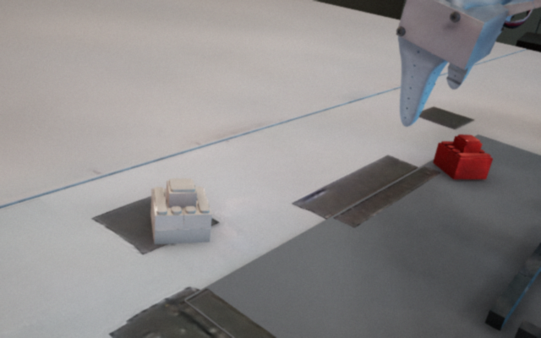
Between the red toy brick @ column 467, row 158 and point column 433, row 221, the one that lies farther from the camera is the red toy brick @ column 467, row 158.
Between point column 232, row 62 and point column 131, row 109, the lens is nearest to point column 131, row 109.
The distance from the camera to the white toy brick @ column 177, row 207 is 0.292 metres.
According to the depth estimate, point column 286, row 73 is 0.674 metres from the camera.
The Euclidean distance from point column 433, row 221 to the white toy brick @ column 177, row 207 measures 0.176 metres.
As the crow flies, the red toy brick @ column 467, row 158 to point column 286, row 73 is 0.316 metres.
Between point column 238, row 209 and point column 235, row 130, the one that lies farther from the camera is point column 235, row 130.
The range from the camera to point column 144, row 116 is 0.473 metres.
